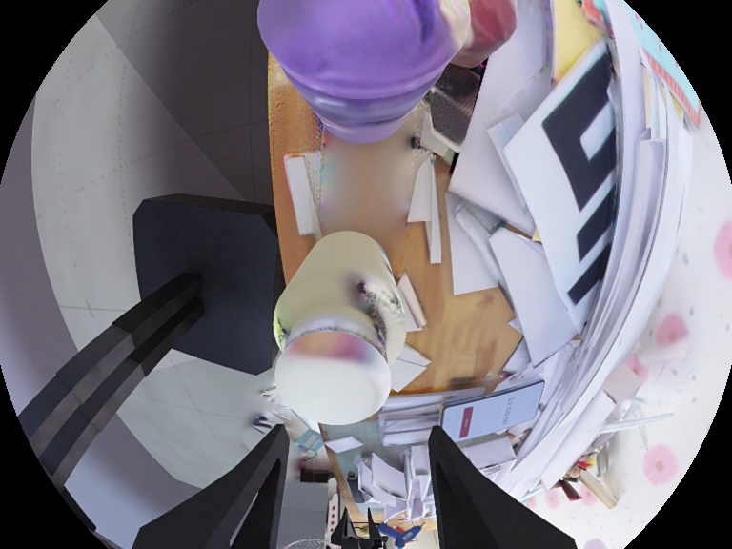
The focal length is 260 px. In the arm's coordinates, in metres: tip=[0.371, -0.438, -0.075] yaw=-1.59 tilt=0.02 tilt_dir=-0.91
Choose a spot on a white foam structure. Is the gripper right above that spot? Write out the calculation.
White foam structure: at (392, 488)
Spot straight below the gripper: (358, 420)
Error right in the picture ≈ 0.047 m
Error up in the picture ≈ -0.345 m
Picture right, in the arm's axes = (cos(yaw), sin(yaw)) = (cos(-1.59), sin(-1.59)) = (-0.019, -1.000)
Picture up, in the arm's axes = (-sin(yaw), cos(yaw)) = (1.000, -0.019)
Move = error right · picture right + error up · picture up = 0.047 · (-0.019, -1.000) + (-0.345) · (1.000, -0.019) = (-0.346, -0.040) m
Goal = tip + move = (0.371, -0.438) + (-0.346, -0.040) = (0.025, -0.478) m
Distance to move = √((-0.346)² + (-0.040)²) = 0.348 m
Lined up (within 0.02 m)? 0.348 ≥ 0.02, so no
